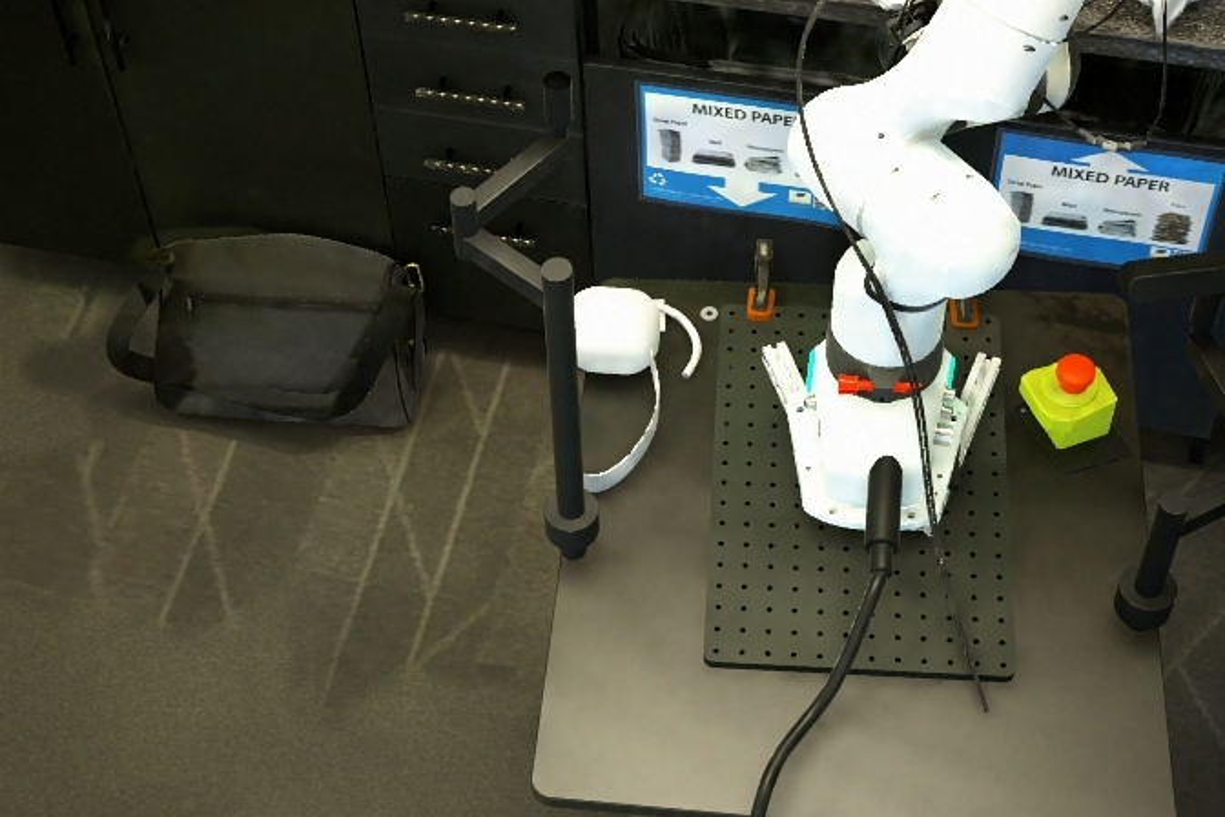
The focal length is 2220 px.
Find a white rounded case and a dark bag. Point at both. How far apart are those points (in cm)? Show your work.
White rounded case: at (602, 327), depth: about 237.4 cm
Dark bag: at (363, 356), depth: about 331.0 cm
Offset across the image: about 32.4 cm
Depth offset = 331.0 - 237.4 = 93.6 cm
Distance = sqrt(offset across the image^2 + depth offset^2) = sqrt(32.4^2 + 93.6^2) = 99.0 cm
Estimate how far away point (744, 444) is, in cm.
235.3
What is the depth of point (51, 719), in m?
3.15
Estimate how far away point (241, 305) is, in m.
3.33
